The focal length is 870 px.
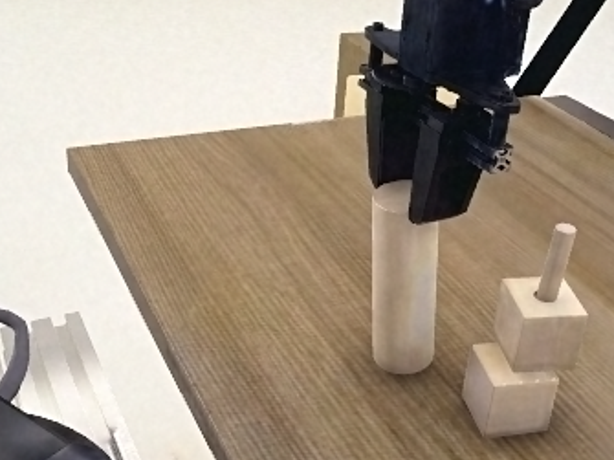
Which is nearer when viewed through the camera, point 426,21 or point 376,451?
point 426,21

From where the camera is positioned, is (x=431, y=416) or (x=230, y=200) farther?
(x=230, y=200)

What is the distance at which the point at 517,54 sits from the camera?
13.69 inches

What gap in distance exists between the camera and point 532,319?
0.35 metres

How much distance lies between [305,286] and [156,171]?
0.16 m

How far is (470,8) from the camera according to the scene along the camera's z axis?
32.6 cm

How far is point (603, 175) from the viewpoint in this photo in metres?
0.62

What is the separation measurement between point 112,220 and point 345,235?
13.6cm

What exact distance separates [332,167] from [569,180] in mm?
172

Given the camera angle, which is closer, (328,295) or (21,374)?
(21,374)

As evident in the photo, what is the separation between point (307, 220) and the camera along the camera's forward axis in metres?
0.54

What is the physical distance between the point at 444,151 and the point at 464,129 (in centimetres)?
1.2

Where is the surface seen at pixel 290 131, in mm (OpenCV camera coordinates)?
(-12, -75, 658)

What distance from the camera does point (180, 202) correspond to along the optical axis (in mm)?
549

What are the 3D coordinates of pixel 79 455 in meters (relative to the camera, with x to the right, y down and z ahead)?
(-0.042, 0.042, 0.169)

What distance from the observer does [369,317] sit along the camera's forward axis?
0.45 metres

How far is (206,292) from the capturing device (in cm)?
46.4
